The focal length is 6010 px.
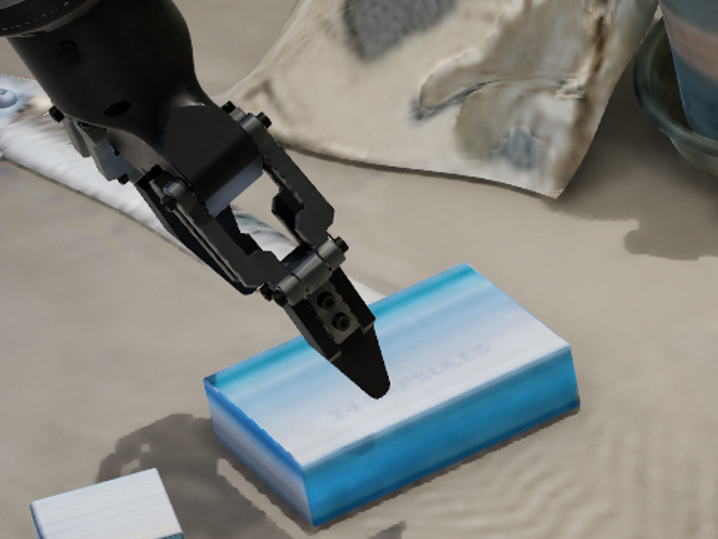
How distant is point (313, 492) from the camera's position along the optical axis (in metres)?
1.944

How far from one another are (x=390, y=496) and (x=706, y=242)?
16.9 cm

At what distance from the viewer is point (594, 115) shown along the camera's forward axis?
2.109 metres

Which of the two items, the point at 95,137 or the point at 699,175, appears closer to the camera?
the point at 95,137

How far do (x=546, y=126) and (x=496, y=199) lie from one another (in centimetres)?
3.1

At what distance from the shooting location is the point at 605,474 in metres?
1.948

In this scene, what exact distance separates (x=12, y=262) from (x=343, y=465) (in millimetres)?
227

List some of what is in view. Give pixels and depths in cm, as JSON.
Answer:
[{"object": "plant pot saucer", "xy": [656, 66], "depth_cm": 213.0}, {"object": "beige crumpled packet", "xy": [451, 61], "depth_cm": 215.7}]

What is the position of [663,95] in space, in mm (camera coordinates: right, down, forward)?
(108, -61, 2127)

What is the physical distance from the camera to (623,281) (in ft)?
6.712

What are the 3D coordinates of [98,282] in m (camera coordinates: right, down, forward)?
(-0.091, 0.005, 2.106)

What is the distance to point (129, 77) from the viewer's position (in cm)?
185.4

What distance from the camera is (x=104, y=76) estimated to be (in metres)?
1.852

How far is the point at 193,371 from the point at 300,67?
0.553 ft

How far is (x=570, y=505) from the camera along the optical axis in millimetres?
1936

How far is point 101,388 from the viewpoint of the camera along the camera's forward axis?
2.047 m
